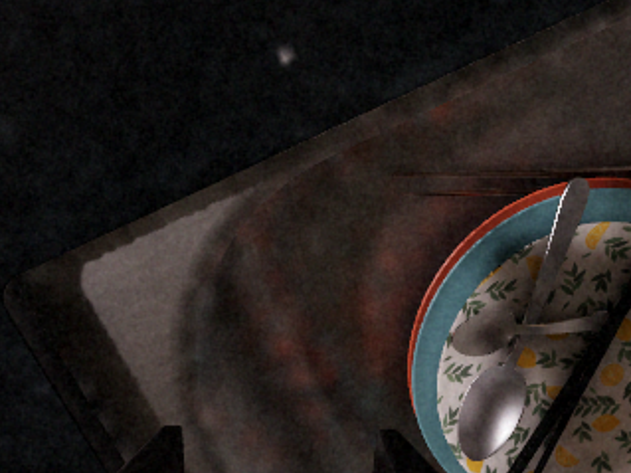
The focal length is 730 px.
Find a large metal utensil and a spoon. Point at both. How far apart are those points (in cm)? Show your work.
Large metal utensil: pixel (495, 392), depth ≈ 46.5 cm
Spoon: pixel (473, 335), depth ≈ 43.6 cm
Offset in the image plane ≈ 4.5 cm
Depth offset = 46.5 - 43.6 = 2.9 cm
Distance = sqrt(offset in the image plane^2 + depth offset^2) = sqrt(4.5^2 + 2.9^2) = 5.4 cm
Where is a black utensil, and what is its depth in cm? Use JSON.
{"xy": [566, 390], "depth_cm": 46.3}
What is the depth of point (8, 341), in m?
0.198
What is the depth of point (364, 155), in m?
0.440
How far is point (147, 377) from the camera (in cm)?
24.0
